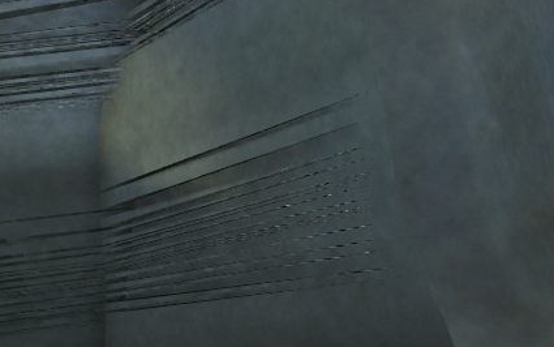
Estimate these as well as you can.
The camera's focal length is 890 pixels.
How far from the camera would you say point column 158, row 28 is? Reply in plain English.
That's 10.0 cm.
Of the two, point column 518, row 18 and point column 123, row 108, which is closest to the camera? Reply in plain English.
Closer: point column 518, row 18
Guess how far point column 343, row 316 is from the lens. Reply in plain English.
8.1 cm or so.
